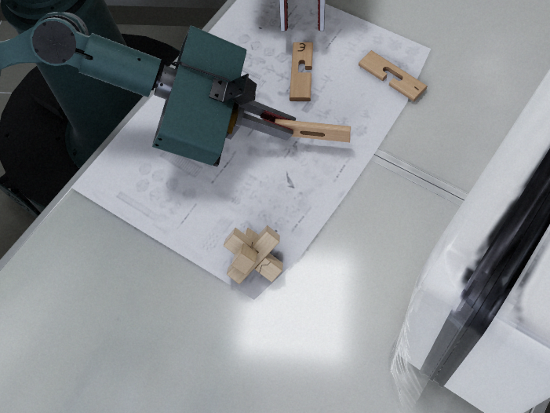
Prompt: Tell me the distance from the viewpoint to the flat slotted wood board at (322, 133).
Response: 0.792 m

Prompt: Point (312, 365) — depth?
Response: 0.700 m

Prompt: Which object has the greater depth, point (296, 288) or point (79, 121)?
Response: point (79, 121)

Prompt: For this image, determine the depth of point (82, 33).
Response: 0.743 m

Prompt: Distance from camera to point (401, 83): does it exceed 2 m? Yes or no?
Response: no

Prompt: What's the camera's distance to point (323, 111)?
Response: 0.840 m

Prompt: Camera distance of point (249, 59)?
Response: 0.888 m

